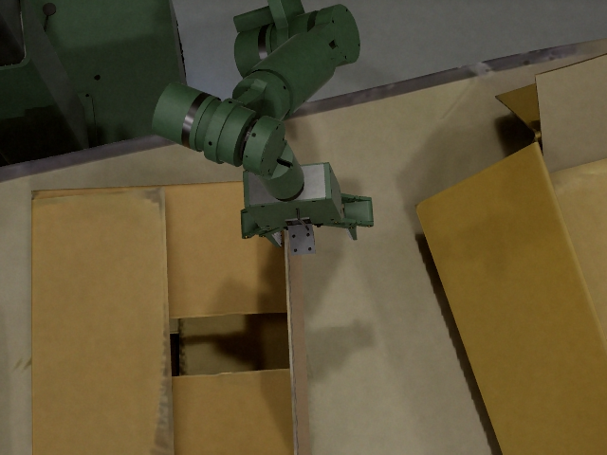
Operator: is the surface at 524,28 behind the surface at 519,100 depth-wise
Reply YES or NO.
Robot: YES.
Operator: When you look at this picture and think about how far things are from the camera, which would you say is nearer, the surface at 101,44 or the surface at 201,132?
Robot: surface at 201,132
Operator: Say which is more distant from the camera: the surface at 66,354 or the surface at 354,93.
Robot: surface at 354,93
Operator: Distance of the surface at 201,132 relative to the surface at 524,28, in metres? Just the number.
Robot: 1.86
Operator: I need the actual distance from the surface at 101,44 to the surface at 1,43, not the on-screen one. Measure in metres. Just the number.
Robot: 0.67
